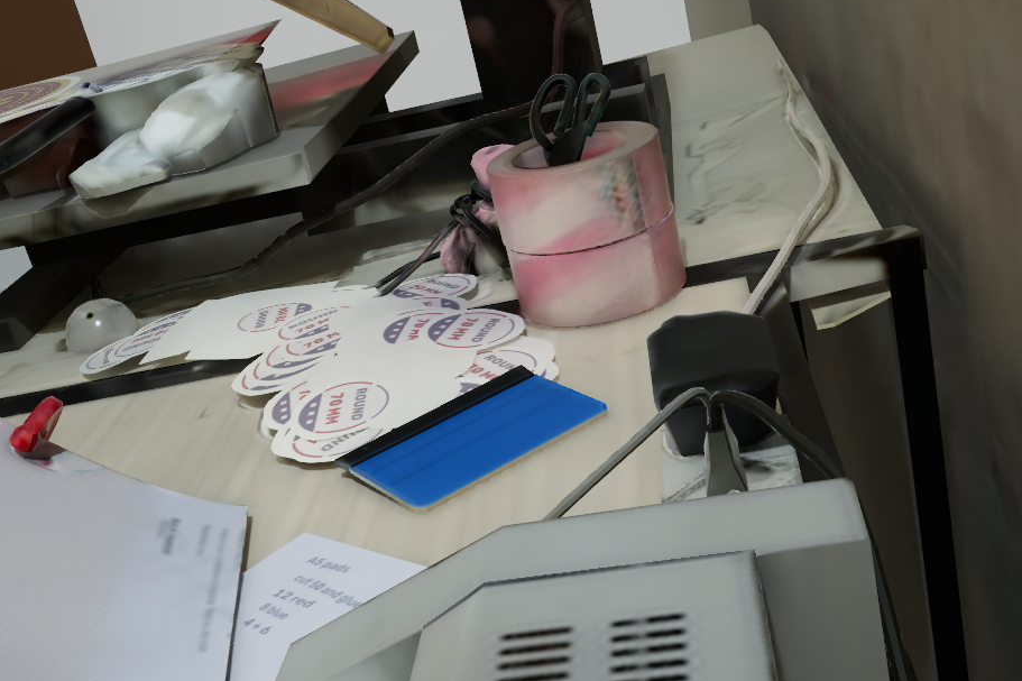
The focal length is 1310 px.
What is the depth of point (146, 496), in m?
0.69
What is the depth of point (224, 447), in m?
0.82
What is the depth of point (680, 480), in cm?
59.1
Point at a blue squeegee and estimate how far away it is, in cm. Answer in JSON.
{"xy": [497, 417], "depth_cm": 74.3}
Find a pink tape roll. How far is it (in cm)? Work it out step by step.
Location: (531, 209)
Opposite edges: (494, 209), (665, 169)
Size in the image = sqrt((665 - 494)^2 + (209 - 169)^2) = 176 px
True size ≈ 11.3 cm
Distance from the camera = focal length * true size / size in the image = 1310 * 11.3 / 176 = 84.1 cm
